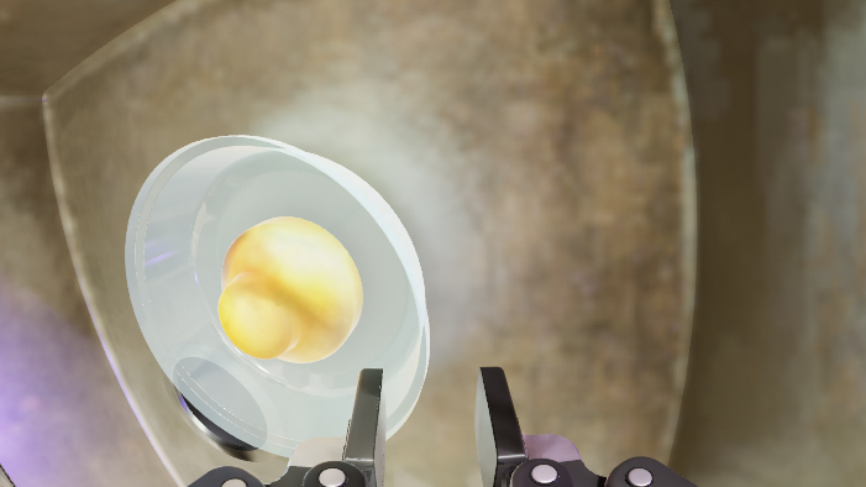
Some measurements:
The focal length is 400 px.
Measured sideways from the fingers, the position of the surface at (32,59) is 23.0 centimetres left.
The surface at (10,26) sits 24.1 centimetres from the gripper's fingertips.
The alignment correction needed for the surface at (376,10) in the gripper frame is 2.1 centimetres left and 12.5 centimetres up.
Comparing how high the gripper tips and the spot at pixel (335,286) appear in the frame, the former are lower.
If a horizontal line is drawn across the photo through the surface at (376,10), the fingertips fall below it.
